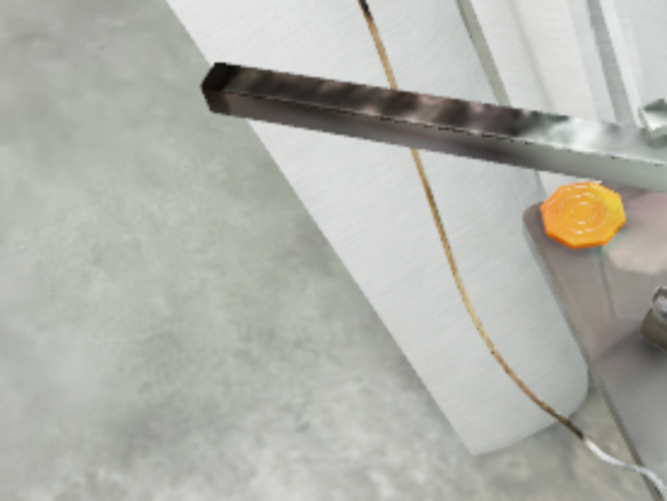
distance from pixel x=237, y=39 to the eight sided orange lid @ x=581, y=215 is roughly 0.32 m
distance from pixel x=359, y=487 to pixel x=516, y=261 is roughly 0.54 m
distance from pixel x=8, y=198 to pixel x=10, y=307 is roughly 0.24 m
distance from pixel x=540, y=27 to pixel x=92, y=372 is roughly 1.19 m
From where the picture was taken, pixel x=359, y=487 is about 1.85 m away.
